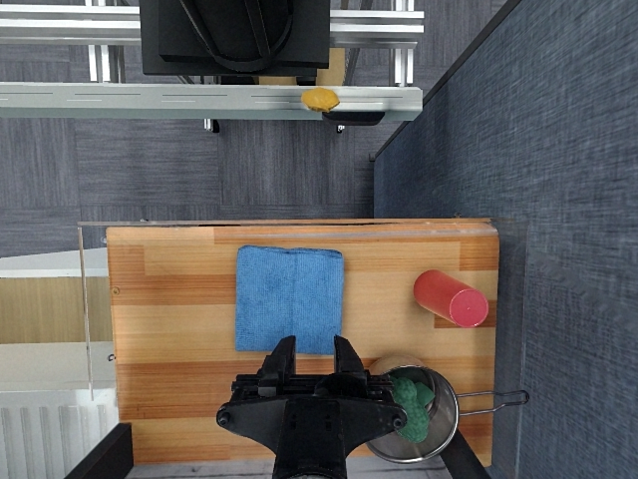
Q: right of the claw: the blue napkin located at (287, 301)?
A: no
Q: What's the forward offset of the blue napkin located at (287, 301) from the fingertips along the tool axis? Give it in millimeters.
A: about 36 mm
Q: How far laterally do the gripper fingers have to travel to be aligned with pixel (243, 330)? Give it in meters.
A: left: 0.071 m
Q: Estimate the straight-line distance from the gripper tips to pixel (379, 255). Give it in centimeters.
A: about 10.7 cm
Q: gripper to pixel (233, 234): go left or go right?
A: left
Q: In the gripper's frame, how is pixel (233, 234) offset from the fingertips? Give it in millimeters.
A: left: 82 mm / up: 93 mm / forward: 43 mm
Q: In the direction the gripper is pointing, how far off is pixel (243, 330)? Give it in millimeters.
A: about 35 mm
